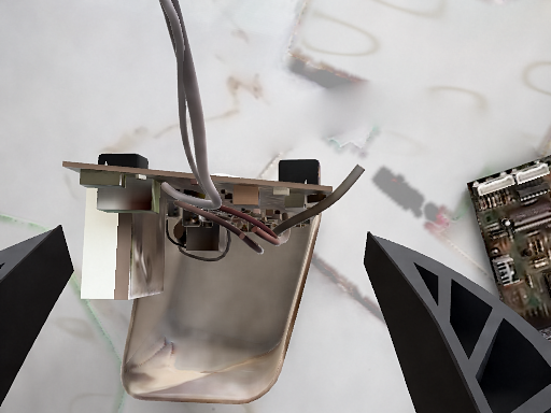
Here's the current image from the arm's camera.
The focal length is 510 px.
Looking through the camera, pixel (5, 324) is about 4.4 inches away.
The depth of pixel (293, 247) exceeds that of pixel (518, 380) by 8.7 inches.
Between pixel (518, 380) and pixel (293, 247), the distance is 8.8 inches.
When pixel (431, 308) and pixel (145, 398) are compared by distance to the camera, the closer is pixel (431, 308).
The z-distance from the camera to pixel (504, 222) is 12.1 inches.
